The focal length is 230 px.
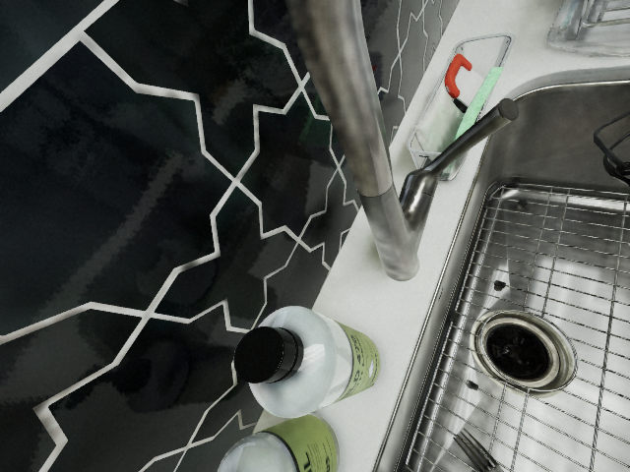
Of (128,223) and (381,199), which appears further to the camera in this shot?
(381,199)

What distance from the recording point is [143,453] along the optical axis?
0.174 meters

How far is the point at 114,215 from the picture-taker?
12.3 cm

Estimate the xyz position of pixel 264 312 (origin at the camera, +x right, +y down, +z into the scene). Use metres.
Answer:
(-0.053, 0.080, 0.246)

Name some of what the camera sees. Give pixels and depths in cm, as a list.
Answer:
- sink bottom grid (487, 203): 51.3 cm
- bottle (346, 374): 14.9 cm

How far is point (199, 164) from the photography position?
151mm

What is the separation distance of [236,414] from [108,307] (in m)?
0.199

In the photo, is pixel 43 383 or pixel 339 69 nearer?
pixel 339 69

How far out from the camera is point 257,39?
161 mm

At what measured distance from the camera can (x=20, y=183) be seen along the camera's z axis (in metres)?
0.095

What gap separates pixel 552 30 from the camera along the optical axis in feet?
1.227

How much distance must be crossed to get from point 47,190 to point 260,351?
11.9 cm

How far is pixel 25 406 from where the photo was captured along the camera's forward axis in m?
0.114

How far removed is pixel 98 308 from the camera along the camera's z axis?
12.8 centimetres

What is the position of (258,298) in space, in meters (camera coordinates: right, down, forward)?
(-0.056, 0.062, 0.233)

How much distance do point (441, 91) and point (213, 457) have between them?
531 millimetres

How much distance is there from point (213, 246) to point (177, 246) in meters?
0.026
